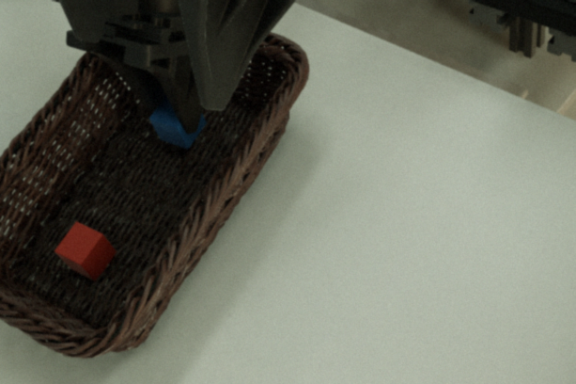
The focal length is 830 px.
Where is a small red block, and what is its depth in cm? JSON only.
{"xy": [80, 257], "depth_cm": 62.3}
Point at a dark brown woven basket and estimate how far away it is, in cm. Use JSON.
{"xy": [40, 322], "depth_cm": 57.9}
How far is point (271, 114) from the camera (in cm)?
61.2
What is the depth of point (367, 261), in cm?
60.7
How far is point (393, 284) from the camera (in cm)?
59.1
